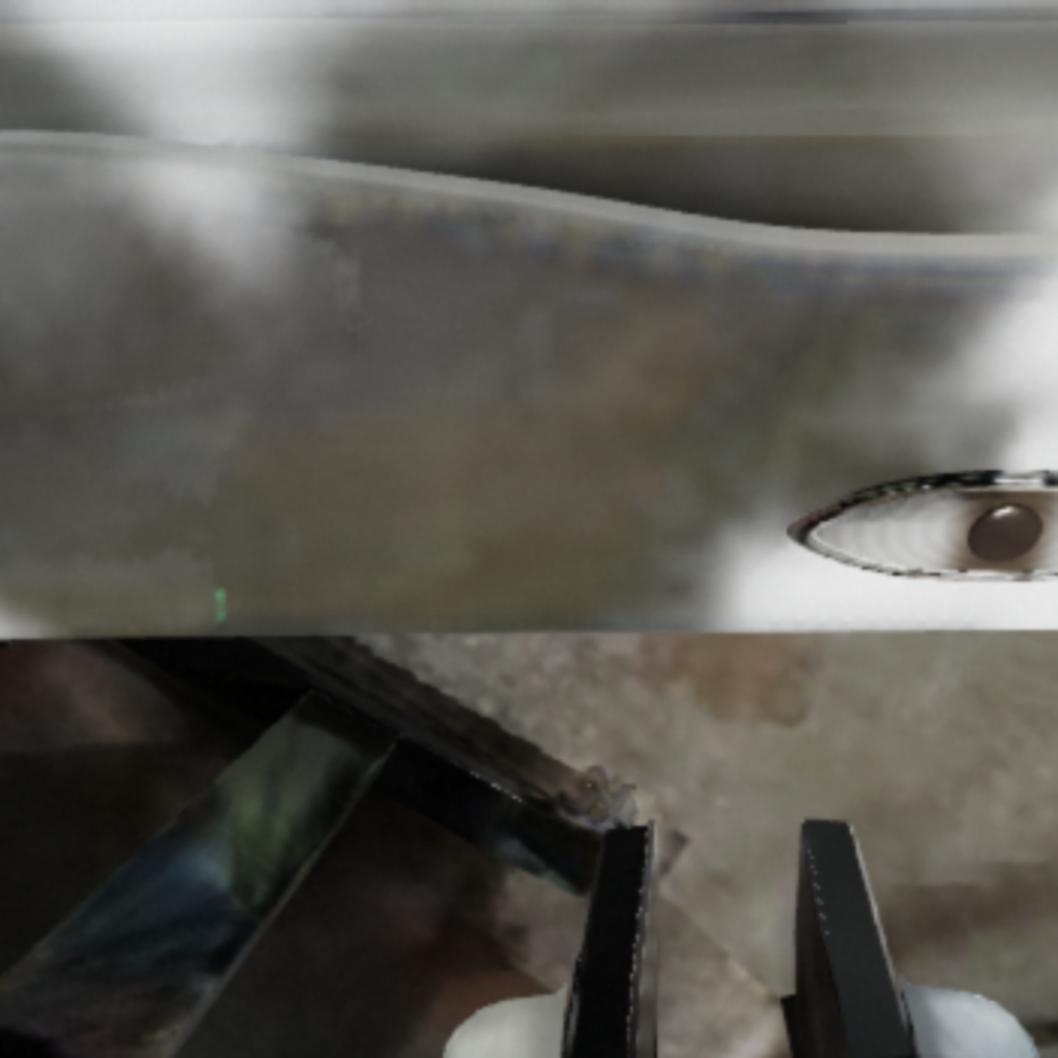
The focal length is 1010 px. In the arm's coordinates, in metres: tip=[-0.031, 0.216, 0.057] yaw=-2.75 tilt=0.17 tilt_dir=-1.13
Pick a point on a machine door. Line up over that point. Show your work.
Machine door: at (308, 375)
Spot straight below the gripper: (709, 613)
Offset right in the image ≈ -0.085 m
Offset up in the image ≈ 0.061 m
Image right, in the arm's axes = (cos(yaw), sin(yaw)) = (cos(-2.75), sin(-2.75)) = (-0.924, -0.382)
Image up, in the arm's axes = (-sin(yaw), cos(yaw)) = (0.382, -0.924)
Move = offset right * image right + offset up * image up = -0.085 * (-0.924, -0.382) + 0.061 * (0.382, -0.924) = (0.102, -0.024) m
New position = tip + move = (-0.031, 0.216) + (0.102, -0.024) = (0.071, 0.192) m
Distance to move = sqrt(0.102^2 + (-0.024)^2) = 0.105 m
Lined up before the move (within 0.02 m)? 0.105 >= 0.02, so no
